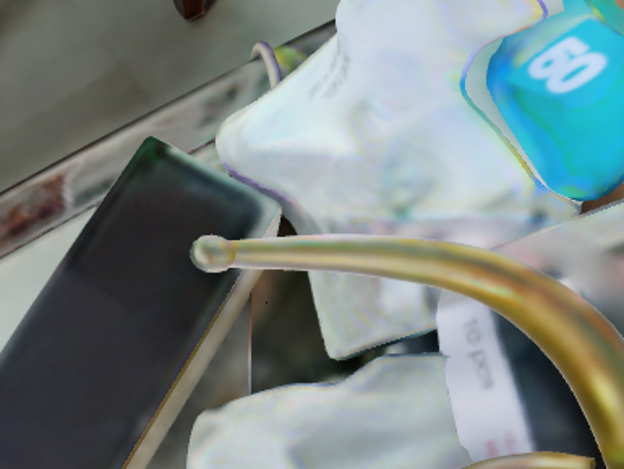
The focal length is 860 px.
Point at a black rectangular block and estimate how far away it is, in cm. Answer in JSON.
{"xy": [132, 361], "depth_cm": 26.6}
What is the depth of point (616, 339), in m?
0.231
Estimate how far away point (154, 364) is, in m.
0.266
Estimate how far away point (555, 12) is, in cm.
26.5
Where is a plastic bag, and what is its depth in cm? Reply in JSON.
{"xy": [418, 114], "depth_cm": 27.4}
